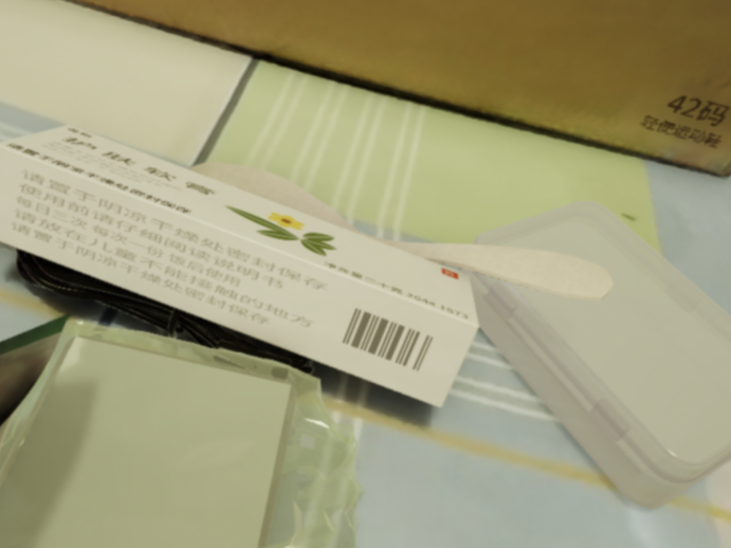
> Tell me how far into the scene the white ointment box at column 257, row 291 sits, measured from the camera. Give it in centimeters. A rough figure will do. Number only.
17
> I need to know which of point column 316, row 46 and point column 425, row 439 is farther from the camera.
point column 316, row 46
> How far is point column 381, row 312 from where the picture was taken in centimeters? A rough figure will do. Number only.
17
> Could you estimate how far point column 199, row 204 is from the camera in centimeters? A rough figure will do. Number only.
18
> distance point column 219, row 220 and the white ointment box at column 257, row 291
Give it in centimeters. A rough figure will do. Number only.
2
